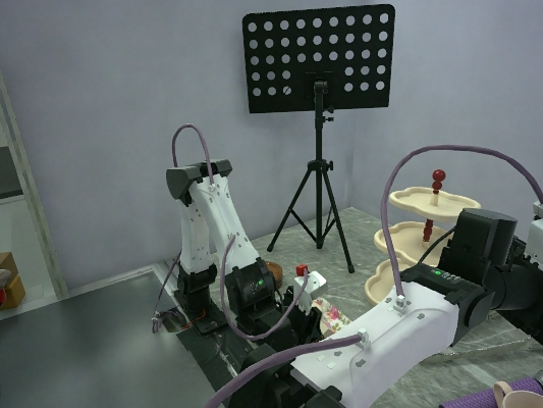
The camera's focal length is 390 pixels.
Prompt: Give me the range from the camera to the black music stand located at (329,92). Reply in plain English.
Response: Estimated at 44 inches.

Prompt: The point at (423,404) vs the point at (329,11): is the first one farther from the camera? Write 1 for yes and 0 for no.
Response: 0

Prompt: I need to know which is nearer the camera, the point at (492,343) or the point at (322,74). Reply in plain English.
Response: The closer one is the point at (492,343).

